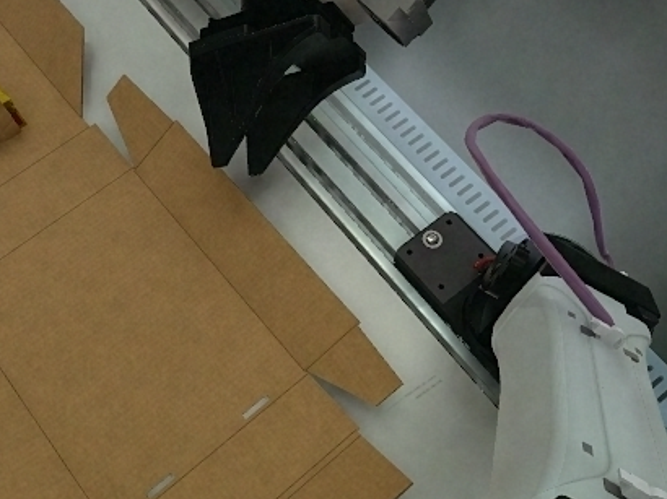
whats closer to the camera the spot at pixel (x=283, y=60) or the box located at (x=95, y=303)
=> The spot at pixel (x=283, y=60) is closest.
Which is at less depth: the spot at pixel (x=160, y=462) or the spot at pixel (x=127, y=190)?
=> Pretty sure it's the spot at pixel (x=160, y=462).
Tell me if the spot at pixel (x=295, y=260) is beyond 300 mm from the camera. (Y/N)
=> Y.
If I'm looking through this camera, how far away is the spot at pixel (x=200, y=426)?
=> It's roughly 399 mm from the lens.
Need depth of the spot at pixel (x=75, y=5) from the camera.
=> Around 550 mm.
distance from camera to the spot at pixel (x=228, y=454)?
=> Roughly 391 mm.
